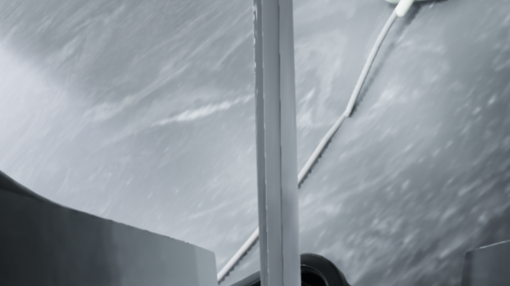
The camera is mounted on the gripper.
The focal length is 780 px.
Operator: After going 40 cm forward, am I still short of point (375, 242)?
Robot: no
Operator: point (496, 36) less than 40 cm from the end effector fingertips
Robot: yes
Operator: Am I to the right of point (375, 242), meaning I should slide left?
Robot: no
